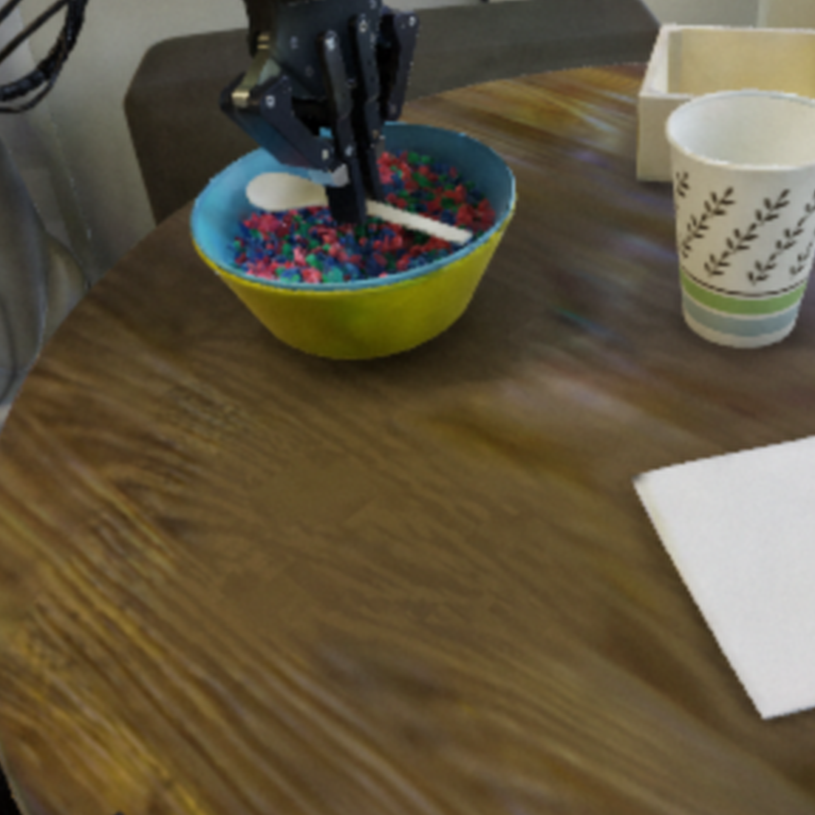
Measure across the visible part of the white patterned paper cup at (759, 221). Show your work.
True size ≈ 13.2 cm
Endpoints: (759, 91), (759, 345)
Size in pixels = 345 - 91 = 254 px
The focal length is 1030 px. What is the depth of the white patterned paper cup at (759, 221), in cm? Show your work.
Depth = focal length * true size / size in pixels = 1030 * 13.2 / 254 = 53.5 cm
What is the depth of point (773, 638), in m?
0.391
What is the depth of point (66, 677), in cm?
40.0
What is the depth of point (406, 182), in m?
0.609
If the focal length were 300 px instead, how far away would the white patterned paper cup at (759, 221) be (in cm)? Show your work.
Depth = focal length * true size / size in pixels = 300 * 13.2 / 254 = 15.6 cm
